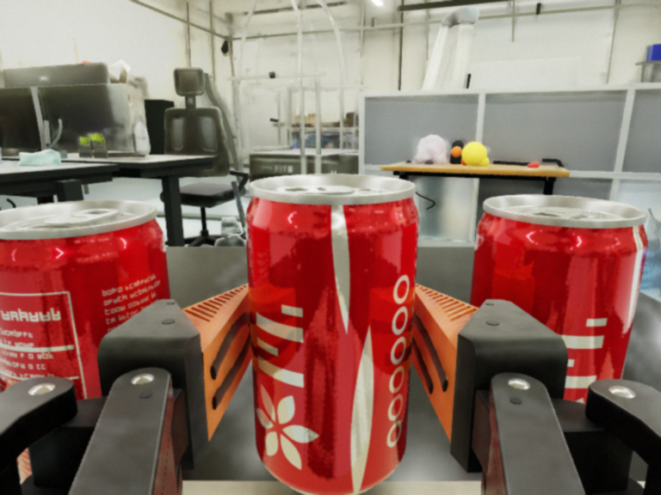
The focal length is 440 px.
Question: Depth reading at the point at (502, 337)?
A) 28.8 cm B) 17.4 cm C) 6.3 cm D) 10.5 cm
Answer: D)

Question: Estimate how far the point at (618, 283) lies from the red soda can @ (364, 248) in the physical scene.
A) 4.9 cm B) 8.5 cm
Answer: B)

Question: Distance from camera to the red soda can @ (364, 248): does it exceed 5 cm?
A) No B) Yes
Answer: B)

Question: How far is the point at (618, 283) from where the picture was taken?
A) 14.0 cm B) 25.5 cm C) 46.4 cm
Answer: A)

Question: Which one is more distant from the lens: the point at (123, 346) or the point at (113, 322)?
A) the point at (123, 346) B) the point at (113, 322)
Answer: B)

